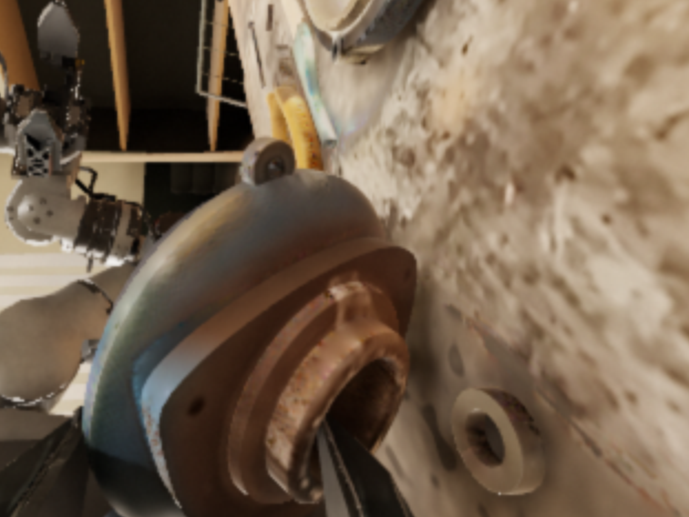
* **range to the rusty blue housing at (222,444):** 9 centimeters.
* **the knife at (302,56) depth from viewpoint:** 24 centimeters.
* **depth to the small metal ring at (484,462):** 13 centimeters.
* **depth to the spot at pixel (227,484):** 10 centimeters.
